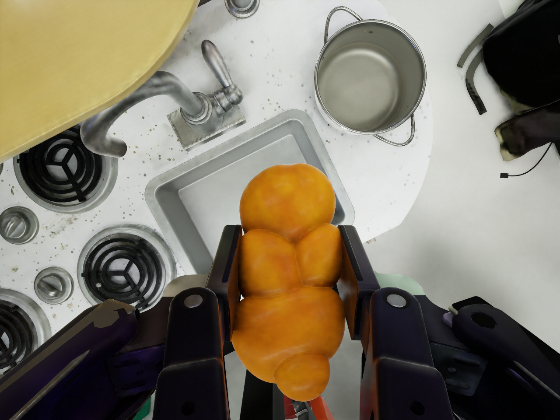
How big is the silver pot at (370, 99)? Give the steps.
Real size ≈ 13.3 cm
Edge pixels: (356, 134), (384, 20)
Size in pixels = sqrt((384 - 356)^2 + (134 - 20)^2) = 117 px
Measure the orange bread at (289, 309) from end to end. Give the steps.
Real size ≈ 7.8 cm
Edge pixels: (284, 394), (298, 162)
Size in pixels = sqrt((298 - 284)^2 + (394 - 162)^2) = 232 px
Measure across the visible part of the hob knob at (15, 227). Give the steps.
Real size ≈ 3.5 cm
Edge pixels: (15, 212), (15, 238)
Size in pixels = 238 - 212 = 26 px
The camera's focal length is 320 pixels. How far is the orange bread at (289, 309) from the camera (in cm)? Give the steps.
Distance from the camera = focal length * real size / size in pixels = 320 * 7.8 / 232 = 10.8 cm
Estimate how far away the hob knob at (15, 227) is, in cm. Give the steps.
Distance from the camera = focal length * real size / size in pixels = 320 * 3.5 / 26 = 43.1 cm
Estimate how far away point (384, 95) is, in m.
0.44
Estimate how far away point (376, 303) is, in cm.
7.9
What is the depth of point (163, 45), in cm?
19.4
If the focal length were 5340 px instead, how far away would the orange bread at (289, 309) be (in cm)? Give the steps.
Distance from the camera = focal length * real size / size in pixels = 5340 * 7.8 / 232 = 179.5 cm
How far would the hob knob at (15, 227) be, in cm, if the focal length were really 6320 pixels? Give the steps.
Distance from the camera = focal length * real size / size in pixels = 6320 * 3.5 / 26 = 850.8 cm
